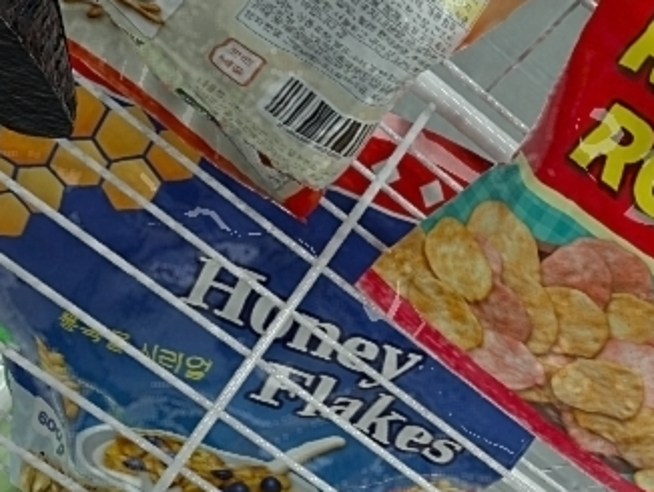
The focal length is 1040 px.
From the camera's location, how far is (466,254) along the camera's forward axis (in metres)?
0.366

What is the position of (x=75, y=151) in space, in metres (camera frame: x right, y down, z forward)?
(-0.088, -0.033, 0.387)

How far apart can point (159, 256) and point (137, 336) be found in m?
0.045

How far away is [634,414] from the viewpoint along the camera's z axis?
14.38 inches

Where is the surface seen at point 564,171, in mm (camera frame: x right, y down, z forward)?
(77, -24, 329)

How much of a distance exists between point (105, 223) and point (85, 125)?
0.129 ft

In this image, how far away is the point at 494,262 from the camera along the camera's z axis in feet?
1.173

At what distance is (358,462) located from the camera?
49.3 cm

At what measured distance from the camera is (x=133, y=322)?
458mm

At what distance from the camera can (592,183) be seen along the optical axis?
32.6 centimetres

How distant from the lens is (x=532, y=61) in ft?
5.616

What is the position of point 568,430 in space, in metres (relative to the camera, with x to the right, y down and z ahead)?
(0.094, 0.072, 0.392)

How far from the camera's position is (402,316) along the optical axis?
392 mm

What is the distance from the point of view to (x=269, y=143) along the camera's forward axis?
35.2cm
